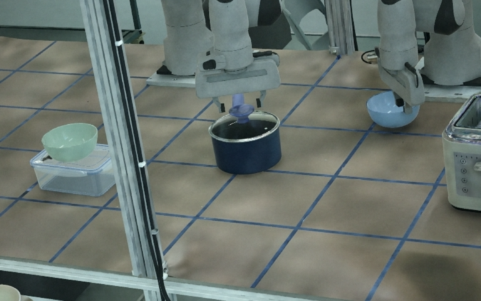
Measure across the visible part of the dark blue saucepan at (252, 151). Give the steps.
True span ≈ 15.9 cm
Opposite edges: (214, 157), (281, 148)
Span in pixels = √((281 − 214)² + (157 − 148)²) = 68 px
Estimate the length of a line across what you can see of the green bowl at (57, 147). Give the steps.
True span ≈ 12.7 cm
Opposite edges: (44, 148), (97, 137)
Span in pixels = √((97 − 44)² + (148 − 137)²) = 54 px
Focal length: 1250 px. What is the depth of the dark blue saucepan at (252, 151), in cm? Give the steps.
Depth = focal length × true span / span in pixels = 1250 × 15.9 / 68 = 292.3 cm
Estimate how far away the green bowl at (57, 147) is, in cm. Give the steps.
Depth = focal length × true span / span in pixels = 1250 × 12.7 / 54 = 294.0 cm
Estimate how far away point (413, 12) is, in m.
2.89
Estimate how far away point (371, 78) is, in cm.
336.4
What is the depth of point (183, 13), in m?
3.43
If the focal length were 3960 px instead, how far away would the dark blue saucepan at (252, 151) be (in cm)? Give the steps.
Depth = focal length × true span / span in pixels = 3960 × 15.9 / 68 = 925.9 cm
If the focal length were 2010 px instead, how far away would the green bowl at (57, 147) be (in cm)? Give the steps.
Depth = focal length × true span / span in pixels = 2010 × 12.7 / 54 = 472.7 cm
